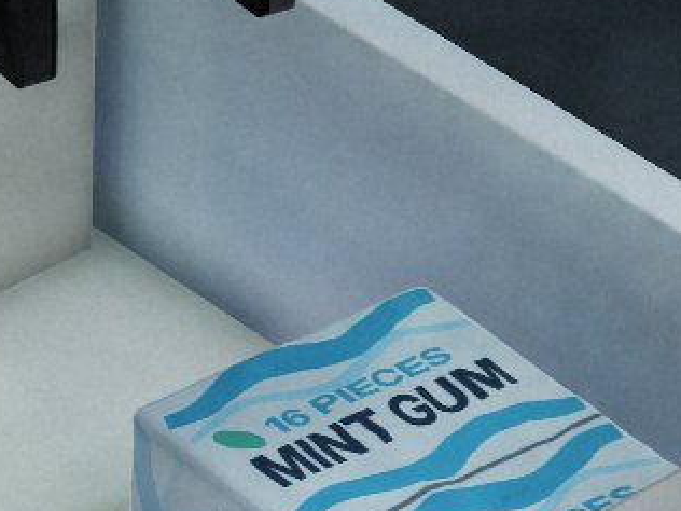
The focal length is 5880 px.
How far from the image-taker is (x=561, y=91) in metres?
2.634

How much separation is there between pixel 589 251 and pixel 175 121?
0.123 meters

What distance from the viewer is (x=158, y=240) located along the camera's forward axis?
124.5 centimetres

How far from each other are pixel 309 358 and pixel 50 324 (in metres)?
0.124

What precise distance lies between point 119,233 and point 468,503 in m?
0.192

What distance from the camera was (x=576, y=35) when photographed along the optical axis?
2.673 metres

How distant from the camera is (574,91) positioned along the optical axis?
263.4 centimetres

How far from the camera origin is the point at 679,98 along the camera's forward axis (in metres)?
2.633

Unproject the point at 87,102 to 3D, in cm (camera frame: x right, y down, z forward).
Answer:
(-5.3, -3.2, 123.2)

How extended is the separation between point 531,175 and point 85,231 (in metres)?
0.142

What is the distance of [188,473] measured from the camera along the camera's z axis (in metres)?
1.095

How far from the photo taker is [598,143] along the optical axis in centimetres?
113.9

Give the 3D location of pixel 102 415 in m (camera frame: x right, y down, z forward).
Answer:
(-0.049, 0.033, 1.205)

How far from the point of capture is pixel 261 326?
1.229 metres

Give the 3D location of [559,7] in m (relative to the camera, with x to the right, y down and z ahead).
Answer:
(0.100, -0.113, 2.692)

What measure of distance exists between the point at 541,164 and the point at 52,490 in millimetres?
125

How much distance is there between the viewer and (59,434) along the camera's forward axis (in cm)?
119.9
